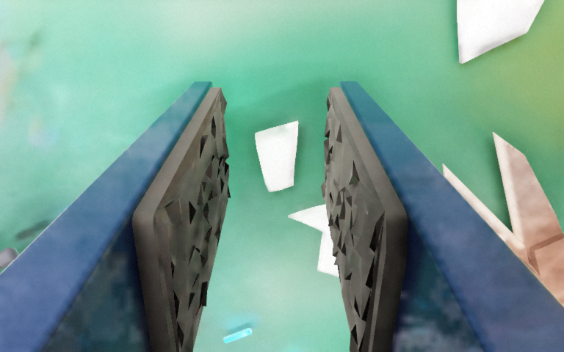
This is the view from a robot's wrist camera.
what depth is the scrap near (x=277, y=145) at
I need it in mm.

100 mm

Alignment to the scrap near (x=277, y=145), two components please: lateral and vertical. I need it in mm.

0 mm right, then 4 mm down

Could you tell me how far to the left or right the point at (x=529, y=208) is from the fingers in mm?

63 mm right

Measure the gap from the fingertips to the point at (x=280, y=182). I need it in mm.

17 mm

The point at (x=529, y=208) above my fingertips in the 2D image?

no

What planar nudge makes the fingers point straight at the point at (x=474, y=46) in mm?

43 mm right, then 19 mm up

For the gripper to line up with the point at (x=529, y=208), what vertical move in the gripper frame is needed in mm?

20 mm down

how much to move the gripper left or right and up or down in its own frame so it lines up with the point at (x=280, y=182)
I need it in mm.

1 mm right, then 14 mm down

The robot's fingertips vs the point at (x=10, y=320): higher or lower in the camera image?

higher

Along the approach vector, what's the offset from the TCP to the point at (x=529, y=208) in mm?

7 mm

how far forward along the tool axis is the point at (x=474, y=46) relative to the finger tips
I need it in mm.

10 mm

